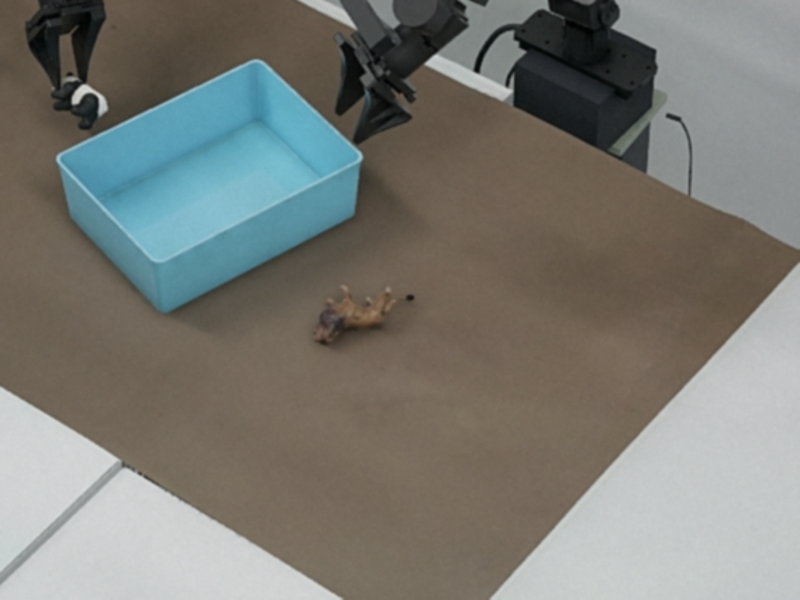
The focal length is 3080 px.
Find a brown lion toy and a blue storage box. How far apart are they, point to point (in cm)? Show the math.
Brown lion toy: pixel (379, 307), depth ≈ 384.4 cm
Blue storage box: pixel (242, 175), depth ≈ 405.8 cm
Gap in the image plane ≈ 24.2 cm
Depth gap = 405.8 - 384.4 = 21.4 cm
Total distance = √(gap in the image plane² + depth gap²) = √(24.2² + 21.4²) = 32.3 cm
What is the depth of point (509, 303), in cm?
389.0
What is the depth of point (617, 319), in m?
3.869
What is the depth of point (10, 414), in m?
3.752
